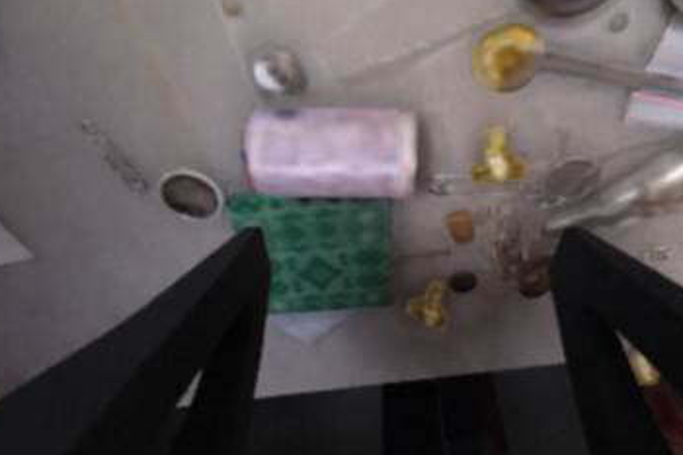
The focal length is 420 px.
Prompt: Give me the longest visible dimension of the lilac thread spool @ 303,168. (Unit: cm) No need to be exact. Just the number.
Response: 5

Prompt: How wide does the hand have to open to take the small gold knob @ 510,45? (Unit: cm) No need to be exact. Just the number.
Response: 2

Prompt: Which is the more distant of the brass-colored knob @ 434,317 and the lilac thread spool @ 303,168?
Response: brass-colored knob

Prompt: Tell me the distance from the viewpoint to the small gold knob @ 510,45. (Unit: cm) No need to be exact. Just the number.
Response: 11

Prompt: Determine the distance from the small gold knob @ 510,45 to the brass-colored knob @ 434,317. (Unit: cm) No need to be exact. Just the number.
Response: 11

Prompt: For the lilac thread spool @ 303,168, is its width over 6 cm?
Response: no

